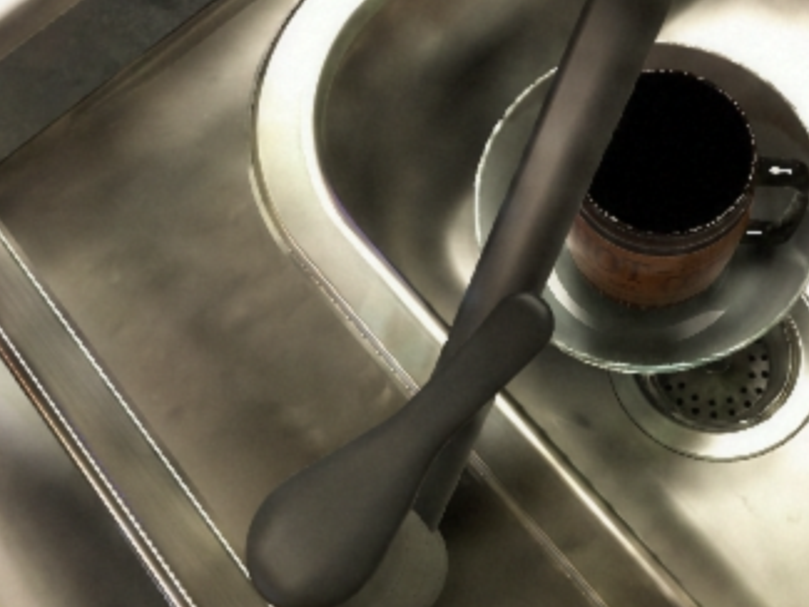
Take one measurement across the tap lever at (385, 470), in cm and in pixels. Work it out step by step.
Physical span ≈ 11.2 cm
Opposite edges: (260, 596), (549, 307)
Span in the image = √((549 - 260)² + (596 - 307)²) = 409 px
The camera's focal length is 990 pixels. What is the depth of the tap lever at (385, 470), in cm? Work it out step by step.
Depth = focal length · physical span / span in the image = 990 · 11.2 / 409 = 27.1 cm
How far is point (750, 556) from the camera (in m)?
0.498
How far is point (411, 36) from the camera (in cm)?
48.7
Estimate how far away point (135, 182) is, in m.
0.434
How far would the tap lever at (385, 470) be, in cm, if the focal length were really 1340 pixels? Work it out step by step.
Depth = focal length · physical span / span in the image = 1340 · 11.2 / 409 = 36.7 cm
